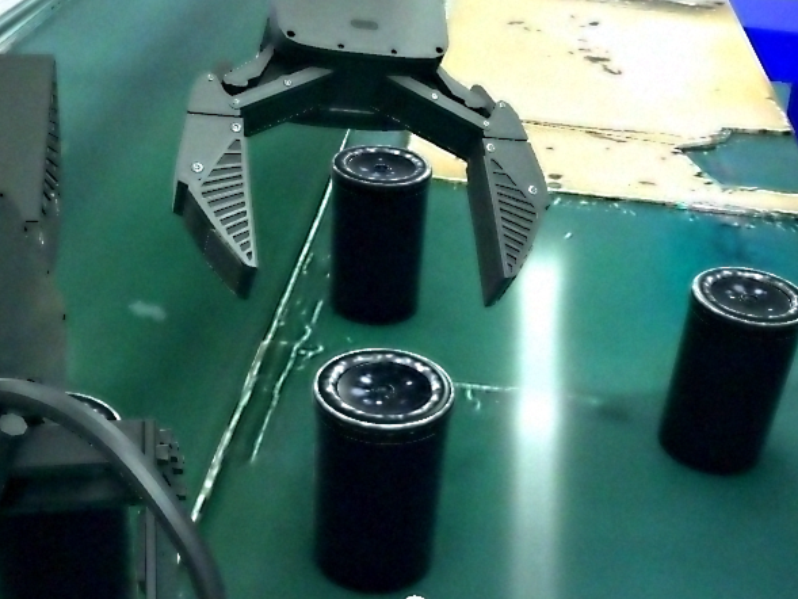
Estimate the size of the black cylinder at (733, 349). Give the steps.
Real size ≈ 11.4 cm
Edges: (694, 469), (760, 271)
Size in pixels = √((760 − 694)² + (469 − 271)²) = 209 px
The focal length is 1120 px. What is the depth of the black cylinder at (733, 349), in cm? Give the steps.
Distance = focal length × real size / size in pixels = 1120 × 11.4 / 209 = 61.1 cm
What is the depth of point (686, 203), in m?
0.92
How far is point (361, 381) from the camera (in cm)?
49.9
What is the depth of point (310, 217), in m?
0.85
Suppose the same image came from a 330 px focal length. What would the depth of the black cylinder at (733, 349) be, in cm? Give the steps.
Distance = focal length × real size / size in pixels = 330 × 11.4 / 209 = 18.0 cm
